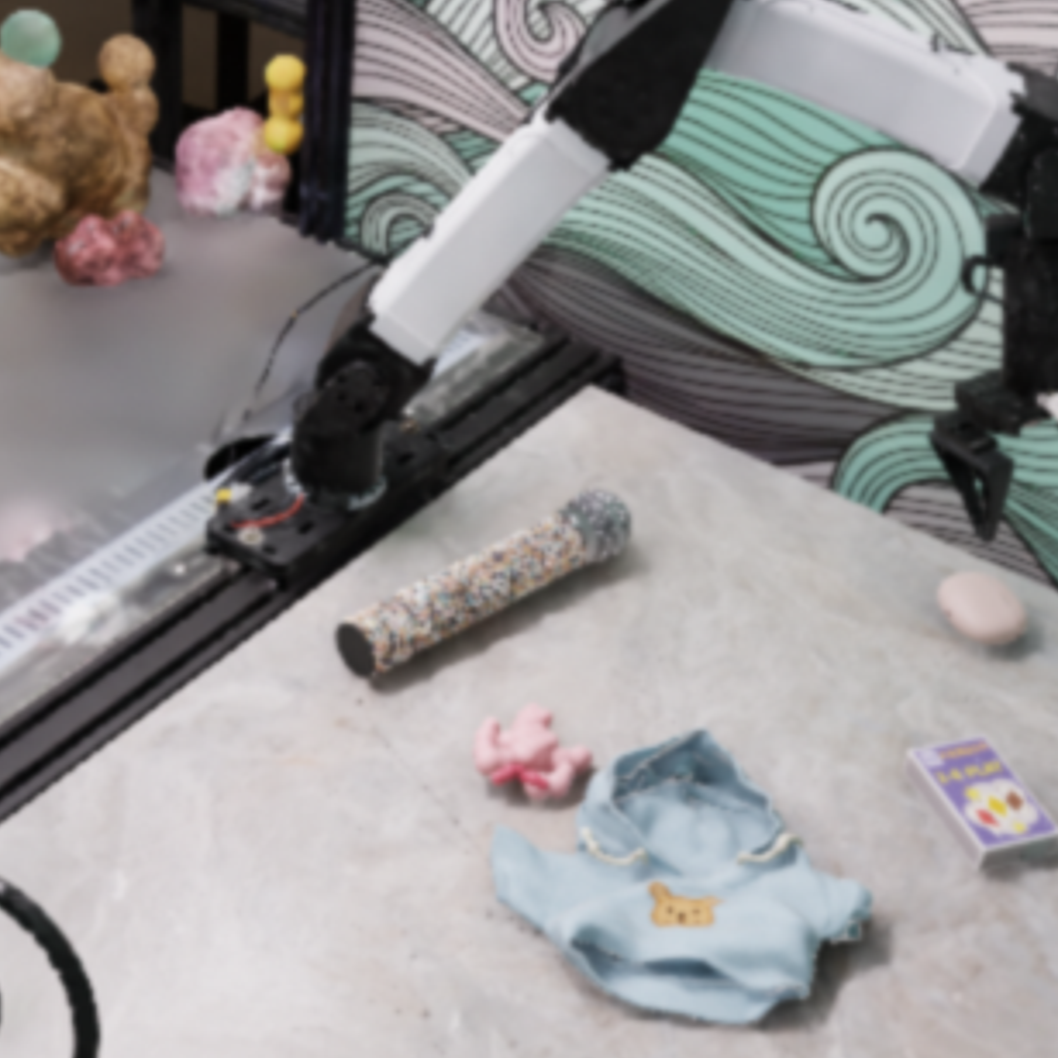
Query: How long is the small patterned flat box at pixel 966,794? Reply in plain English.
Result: Physically, the small patterned flat box at pixel 966,794 is about 0.09 m in length.
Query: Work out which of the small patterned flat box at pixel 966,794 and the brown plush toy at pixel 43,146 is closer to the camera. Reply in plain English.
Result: Checking the small patterned flat box at pixel 966,794 against the brown plush toy at pixel 43,146, the one with less depth is the small patterned flat box.
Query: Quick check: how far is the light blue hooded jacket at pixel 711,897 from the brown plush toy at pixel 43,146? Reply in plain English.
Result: The 3D distance between the light blue hooded jacket at pixel 711,897 and the brown plush toy at pixel 43,146 comes to 0.83 m.
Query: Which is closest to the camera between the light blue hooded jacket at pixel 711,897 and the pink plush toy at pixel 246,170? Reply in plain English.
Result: Of the pink plush toy at pixel 246,170 and the light blue hooded jacket at pixel 711,897, the one nearer the lens is the light blue hooded jacket.
